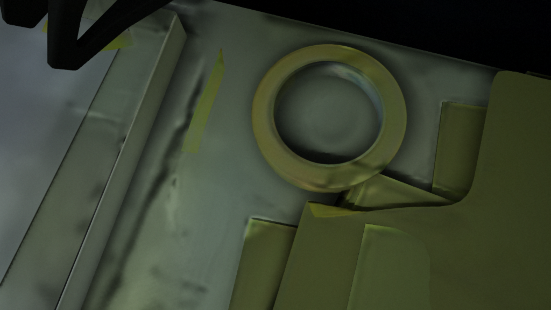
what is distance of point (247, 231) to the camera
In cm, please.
26.0 centimetres, roughly.

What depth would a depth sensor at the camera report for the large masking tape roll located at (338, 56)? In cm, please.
Roughly 27.7 centimetres.

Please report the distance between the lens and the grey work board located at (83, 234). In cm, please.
23.8 centimetres.

